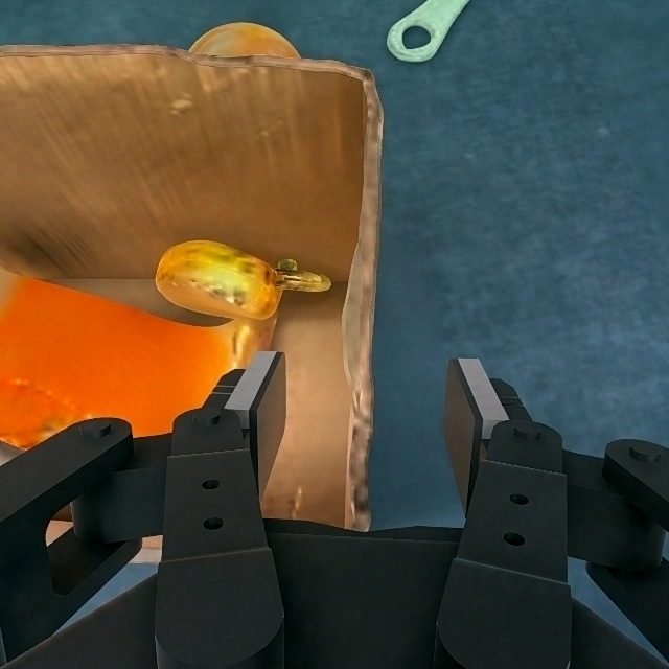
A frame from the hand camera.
Relative to the camera, the light green brush at pixel (435, 21) sits at a depth of 36.9 cm.
Relative to the camera, the spot at (572, 643) sits at a depth of 6.7 cm.
Looking through the camera, the spot at (416, 409) is about 30.7 cm away.
The z-distance from the camera to the spot at (58, 486) is 9.4 cm.
Between the spot at (567, 32) and the spot at (150, 480), the one closer to the camera is the spot at (150, 480).
